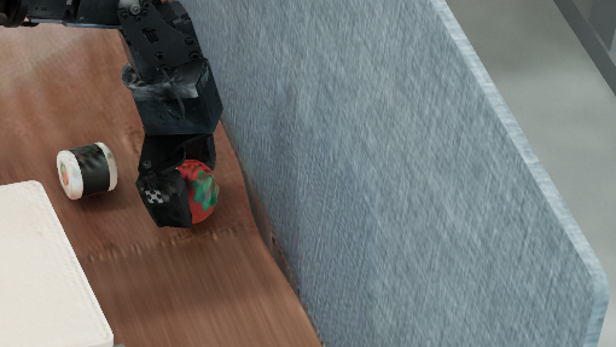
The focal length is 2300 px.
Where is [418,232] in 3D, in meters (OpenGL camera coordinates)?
(0.064, -0.034, -1.339)

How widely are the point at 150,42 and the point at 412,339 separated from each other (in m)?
0.280

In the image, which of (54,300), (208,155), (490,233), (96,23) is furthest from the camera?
(208,155)

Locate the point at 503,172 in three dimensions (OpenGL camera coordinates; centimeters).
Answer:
(10.2, 0.1, -120.6)

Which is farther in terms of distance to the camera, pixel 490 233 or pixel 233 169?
pixel 233 169

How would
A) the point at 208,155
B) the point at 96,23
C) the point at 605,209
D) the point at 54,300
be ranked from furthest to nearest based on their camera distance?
the point at 605,209 > the point at 208,155 > the point at 96,23 > the point at 54,300

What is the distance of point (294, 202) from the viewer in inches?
61.68

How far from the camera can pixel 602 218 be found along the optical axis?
9.044 ft

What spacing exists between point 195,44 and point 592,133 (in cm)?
143.4

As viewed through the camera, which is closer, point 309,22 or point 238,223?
point 309,22

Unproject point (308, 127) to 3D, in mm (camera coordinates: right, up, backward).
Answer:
(0, 30, -1517)

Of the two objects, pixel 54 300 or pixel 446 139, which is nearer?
pixel 446 139

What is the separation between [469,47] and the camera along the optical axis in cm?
124.8

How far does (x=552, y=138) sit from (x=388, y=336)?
148.4 centimetres

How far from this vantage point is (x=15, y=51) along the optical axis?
1.745 metres

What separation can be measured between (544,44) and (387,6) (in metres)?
1.696

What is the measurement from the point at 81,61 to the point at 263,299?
28.7 centimetres

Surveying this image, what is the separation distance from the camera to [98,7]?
4.854 ft

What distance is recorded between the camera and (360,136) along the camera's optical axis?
4.652 feet

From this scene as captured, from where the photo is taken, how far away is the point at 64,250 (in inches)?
55.90

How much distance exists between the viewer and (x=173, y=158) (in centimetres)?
154.8

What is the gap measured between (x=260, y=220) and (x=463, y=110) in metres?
0.423

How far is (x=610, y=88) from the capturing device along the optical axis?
9.709 feet
